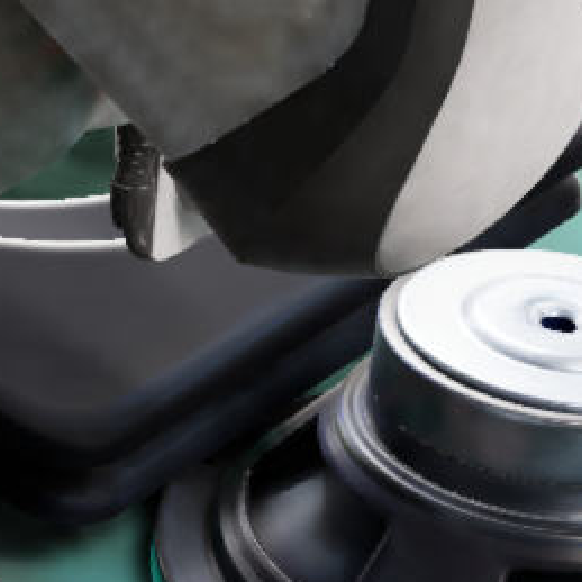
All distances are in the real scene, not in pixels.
From point (84, 196) to point (30, 488) it is 24 cm.
Point (43, 419) and point (52, 322) are 5 cm apart.
Point (43, 419) has a depth from the camera of 100 cm.
Point (84, 196) has a depth from the camera of 124 cm.
The depth at point (423, 347) is 98 cm.
Point (111, 59) lies at roughly 73 cm from the camera.
As the crow flies, point (423, 347) to point (111, 59) is 27 cm.
The depth at point (344, 432) is 101 cm.
